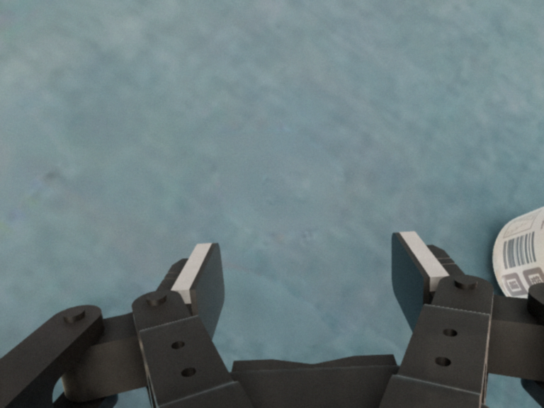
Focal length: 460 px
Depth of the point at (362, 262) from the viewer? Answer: 27.0cm
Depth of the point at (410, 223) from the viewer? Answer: 28.3cm
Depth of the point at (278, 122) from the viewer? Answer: 28.8cm
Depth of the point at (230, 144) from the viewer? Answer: 27.8cm
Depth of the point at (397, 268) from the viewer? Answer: 14.7cm
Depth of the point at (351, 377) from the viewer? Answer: 8.2cm
